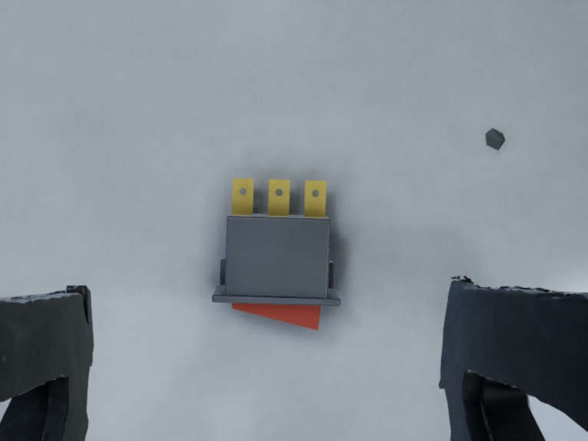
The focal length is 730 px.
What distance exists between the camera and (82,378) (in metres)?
0.091

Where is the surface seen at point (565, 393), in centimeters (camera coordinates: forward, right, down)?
(6.0, 2.2, 1.4)

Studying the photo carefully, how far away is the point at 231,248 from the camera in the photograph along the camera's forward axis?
6.17 inches

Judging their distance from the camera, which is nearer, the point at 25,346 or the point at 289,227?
the point at 25,346

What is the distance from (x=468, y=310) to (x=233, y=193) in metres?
0.085

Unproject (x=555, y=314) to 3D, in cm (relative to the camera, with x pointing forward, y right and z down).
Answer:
(6.2, 2.2, 0.8)

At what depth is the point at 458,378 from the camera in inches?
3.55

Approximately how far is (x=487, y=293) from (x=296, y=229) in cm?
8.1

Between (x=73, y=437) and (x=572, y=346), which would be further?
(x=73, y=437)

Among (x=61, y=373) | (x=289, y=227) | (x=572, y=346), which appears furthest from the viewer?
(x=289, y=227)

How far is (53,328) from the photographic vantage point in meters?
0.079

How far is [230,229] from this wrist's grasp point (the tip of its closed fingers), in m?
0.061

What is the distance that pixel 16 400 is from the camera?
85 mm

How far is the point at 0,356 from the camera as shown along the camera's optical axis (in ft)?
0.205

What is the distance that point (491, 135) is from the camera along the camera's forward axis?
0.166 m

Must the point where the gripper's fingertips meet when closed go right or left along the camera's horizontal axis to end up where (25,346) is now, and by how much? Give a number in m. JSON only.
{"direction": "left", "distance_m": 0.022}

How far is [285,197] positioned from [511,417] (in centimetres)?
8.6

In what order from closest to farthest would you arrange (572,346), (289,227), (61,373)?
(572,346)
(61,373)
(289,227)

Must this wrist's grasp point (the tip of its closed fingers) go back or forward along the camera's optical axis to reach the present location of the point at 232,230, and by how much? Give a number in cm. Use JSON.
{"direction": "forward", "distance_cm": 5.8}

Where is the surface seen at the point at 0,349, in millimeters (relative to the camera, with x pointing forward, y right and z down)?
(62, -26, 11)

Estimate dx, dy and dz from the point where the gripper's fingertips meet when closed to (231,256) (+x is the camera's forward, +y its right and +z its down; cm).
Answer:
(5.9, -1.0, -0.7)

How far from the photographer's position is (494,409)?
8.6 cm

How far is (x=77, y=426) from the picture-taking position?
3.50 inches

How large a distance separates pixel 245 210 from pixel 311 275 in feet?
0.068

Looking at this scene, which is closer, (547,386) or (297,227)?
(547,386)

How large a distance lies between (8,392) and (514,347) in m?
0.048
